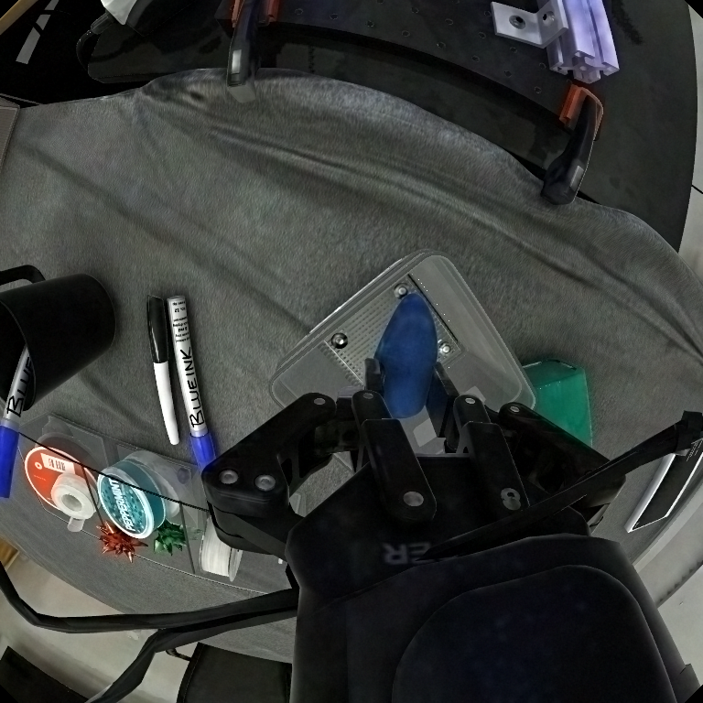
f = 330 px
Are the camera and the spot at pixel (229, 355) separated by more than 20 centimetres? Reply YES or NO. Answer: YES
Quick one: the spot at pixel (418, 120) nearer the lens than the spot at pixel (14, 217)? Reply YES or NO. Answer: YES
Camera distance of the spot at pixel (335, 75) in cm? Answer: 17.7 centimetres
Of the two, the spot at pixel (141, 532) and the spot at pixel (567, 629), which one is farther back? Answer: The spot at pixel (141, 532)
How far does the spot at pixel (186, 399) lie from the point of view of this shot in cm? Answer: 24.3 centimetres
